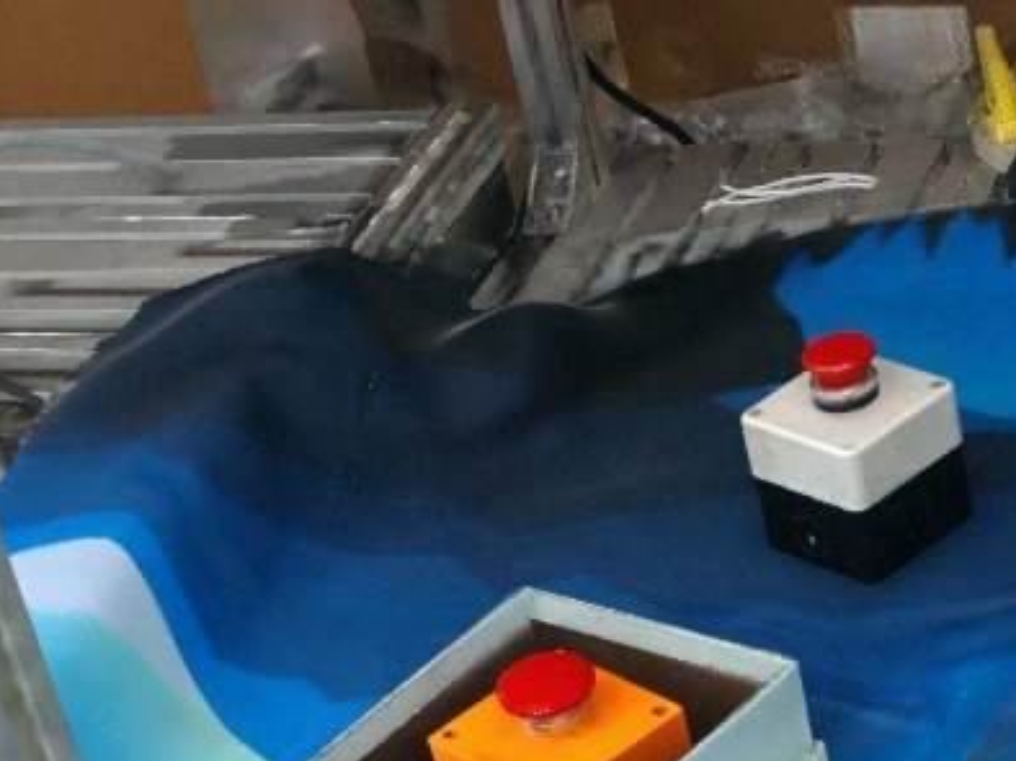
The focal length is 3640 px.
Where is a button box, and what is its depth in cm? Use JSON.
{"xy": [839, 496], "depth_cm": 159.5}
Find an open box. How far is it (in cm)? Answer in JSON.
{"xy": [762, 728], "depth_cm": 143.4}
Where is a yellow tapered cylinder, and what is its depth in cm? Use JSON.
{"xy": [1006, 117], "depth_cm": 191.7}
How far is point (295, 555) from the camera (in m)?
1.69
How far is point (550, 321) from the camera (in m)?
1.80
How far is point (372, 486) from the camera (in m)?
1.74
